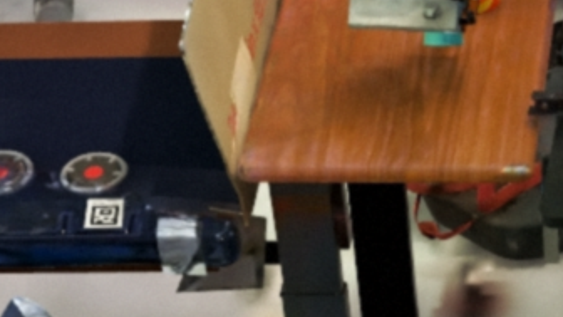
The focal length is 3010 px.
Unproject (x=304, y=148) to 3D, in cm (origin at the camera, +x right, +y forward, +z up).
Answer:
(2.7, 357.3, 1.2)

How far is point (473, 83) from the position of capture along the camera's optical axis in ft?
11.97

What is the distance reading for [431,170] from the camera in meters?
3.51

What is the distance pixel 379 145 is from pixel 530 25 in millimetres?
301

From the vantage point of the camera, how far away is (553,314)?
448.7 cm

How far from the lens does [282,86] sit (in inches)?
145.12

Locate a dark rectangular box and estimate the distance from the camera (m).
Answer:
[103,135], 3.820 m

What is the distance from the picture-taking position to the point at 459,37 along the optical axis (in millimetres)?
3655

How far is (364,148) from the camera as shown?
3.56m

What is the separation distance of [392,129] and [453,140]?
0.08 meters

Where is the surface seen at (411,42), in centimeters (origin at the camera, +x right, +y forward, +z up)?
(16.1, 373.6, 14.4)

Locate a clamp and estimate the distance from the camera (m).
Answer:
[555, 101], 3.539 m

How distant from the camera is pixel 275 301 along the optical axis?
4.58 metres

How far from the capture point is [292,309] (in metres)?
3.71
